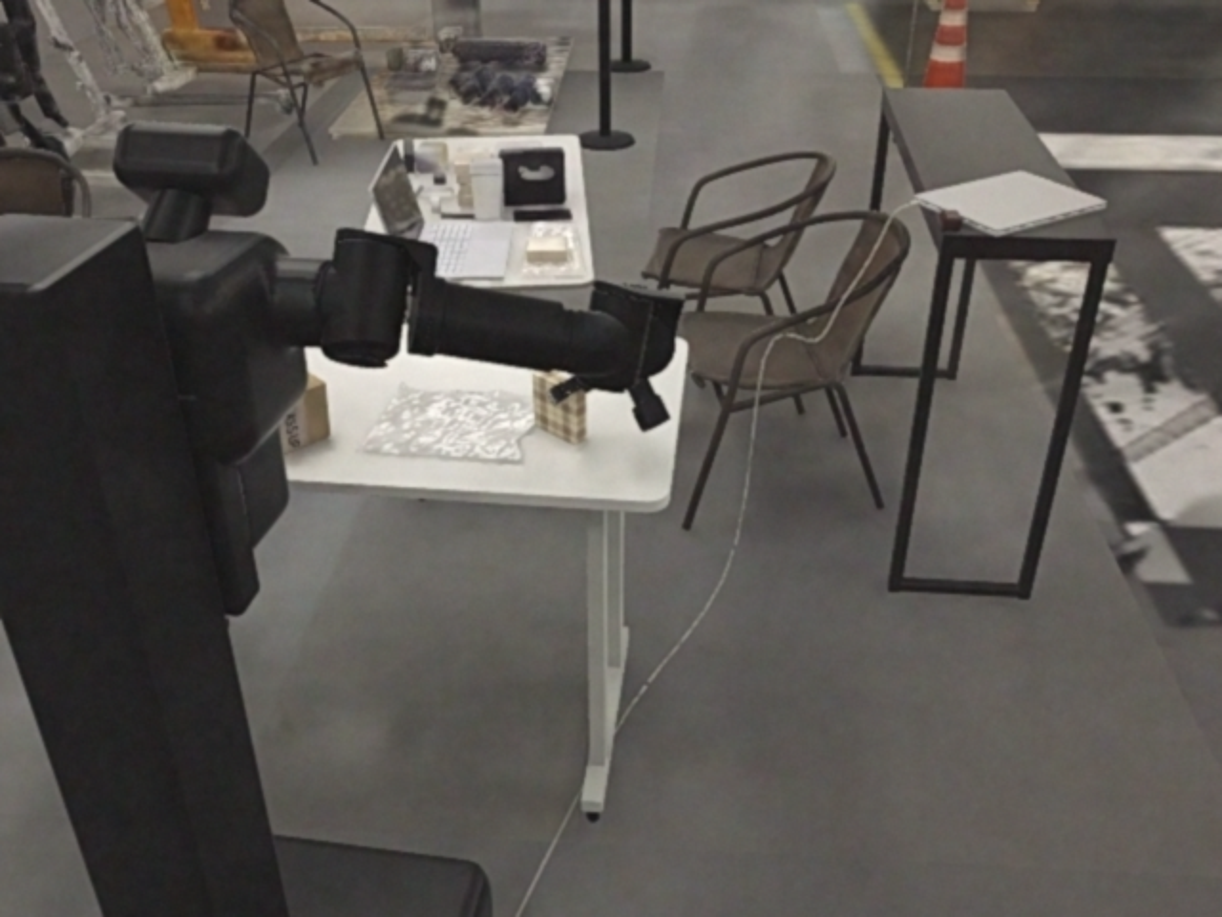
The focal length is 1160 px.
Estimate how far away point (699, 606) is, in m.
2.84
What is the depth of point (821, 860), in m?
2.20
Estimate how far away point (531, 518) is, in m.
3.16
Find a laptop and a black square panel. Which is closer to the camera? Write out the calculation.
Laptop: at (394, 197), depth ~ 286.2 cm
Black square panel: at (529, 170), depth ~ 319.2 cm
Comparison: 286.2 < 319.2
Answer: laptop
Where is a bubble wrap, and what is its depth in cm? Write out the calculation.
Pixel: (449, 436)
Endpoints: (380, 417), (530, 426)
Size in the image = sqrt((530 - 380)**2 + (426 - 417)**2) = 150 px
Actual size ~ 26.6 cm
Distance from the camera = focal length * actual size / size in the image = 1160 * 26.6 / 150 = 205.7 cm
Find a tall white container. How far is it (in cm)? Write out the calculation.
Pixel: (489, 184)
Endpoints: (485, 158), (488, 219)
Size in the image = sqrt((488 - 485)**2 + (219 - 158)**2) = 61 px
Actual size ~ 16.2 cm
Distance from the camera = focal length * actual size / size in the image = 1160 * 16.2 / 61 = 308.1 cm
